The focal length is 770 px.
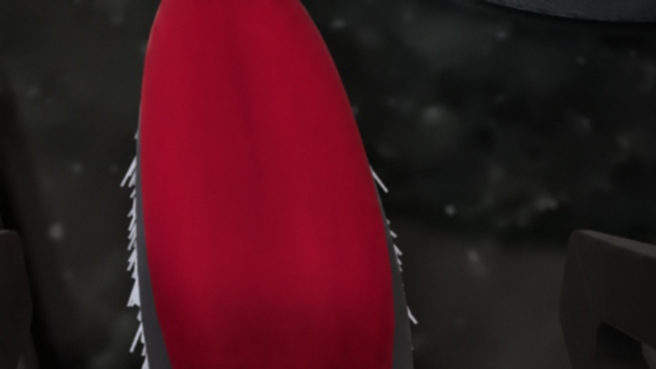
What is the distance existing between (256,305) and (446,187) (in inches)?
3.58

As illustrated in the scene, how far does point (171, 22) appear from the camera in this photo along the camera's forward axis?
143 mm

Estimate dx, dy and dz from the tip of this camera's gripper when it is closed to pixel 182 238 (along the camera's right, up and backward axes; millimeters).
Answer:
(-18, 4, -12)

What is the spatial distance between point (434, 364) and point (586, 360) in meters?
0.080

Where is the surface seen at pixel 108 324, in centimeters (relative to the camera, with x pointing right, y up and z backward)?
(-5.1, -3.3, -17.9)

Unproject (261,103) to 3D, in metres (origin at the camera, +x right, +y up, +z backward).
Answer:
(-0.011, 0.014, -0.134)

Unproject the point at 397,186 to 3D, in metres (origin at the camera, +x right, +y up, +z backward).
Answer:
(0.018, 0.000, -0.198)

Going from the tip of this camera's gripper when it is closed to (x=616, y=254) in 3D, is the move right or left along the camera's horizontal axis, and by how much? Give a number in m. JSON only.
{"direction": "right", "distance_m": 0.038}

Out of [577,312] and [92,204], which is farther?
[92,204]

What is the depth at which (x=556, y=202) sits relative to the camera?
0.646 feet

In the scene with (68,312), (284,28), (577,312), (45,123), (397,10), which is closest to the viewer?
(577,312)

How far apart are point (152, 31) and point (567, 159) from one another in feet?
0.373

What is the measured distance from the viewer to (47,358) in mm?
175

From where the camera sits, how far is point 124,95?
0.208 meters

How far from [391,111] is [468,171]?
0.027 m

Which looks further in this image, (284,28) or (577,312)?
(284,28)

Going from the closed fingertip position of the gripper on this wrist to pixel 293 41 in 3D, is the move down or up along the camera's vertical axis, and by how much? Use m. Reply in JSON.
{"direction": "up", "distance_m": 0.039}

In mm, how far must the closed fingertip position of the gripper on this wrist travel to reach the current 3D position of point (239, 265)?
14

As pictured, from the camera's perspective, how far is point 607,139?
0.206 metres

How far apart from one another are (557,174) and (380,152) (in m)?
0.046

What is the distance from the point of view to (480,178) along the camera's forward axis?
0.199 meters

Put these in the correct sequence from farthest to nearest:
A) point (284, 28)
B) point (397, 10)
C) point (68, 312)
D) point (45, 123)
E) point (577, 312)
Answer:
1. point (397, 10)
2. point (45, 123)
3. point (68, 312)
4. point (284, 28)
5. point (577, 312)

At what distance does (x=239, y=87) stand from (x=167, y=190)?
0.077ft

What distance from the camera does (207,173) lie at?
0.412 feet

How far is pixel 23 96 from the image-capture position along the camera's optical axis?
0.207 meters

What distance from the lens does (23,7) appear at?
221 millimetres

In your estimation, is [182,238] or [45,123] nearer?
[182,238]
